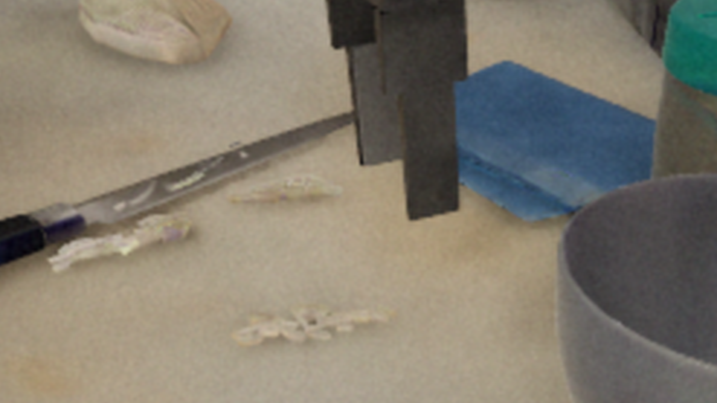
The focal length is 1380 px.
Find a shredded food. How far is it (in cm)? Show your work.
Pixel: (256, 323)
Edge pixels: (249, 326), (394, 312)
Size in pixels = √((394 − 249)² + (326 − 312)²) = 146 px
Actual size ≈ 6.4 cm
Distance = focal length × actual size ÷ size in pixels = 1380 × 6.4 ÷ 146 = 60.5 cm
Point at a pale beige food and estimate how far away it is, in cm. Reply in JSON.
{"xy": [178, 27], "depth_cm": 82.2}
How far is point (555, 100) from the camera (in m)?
0.747
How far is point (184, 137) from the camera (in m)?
0.749
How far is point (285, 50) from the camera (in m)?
0.852
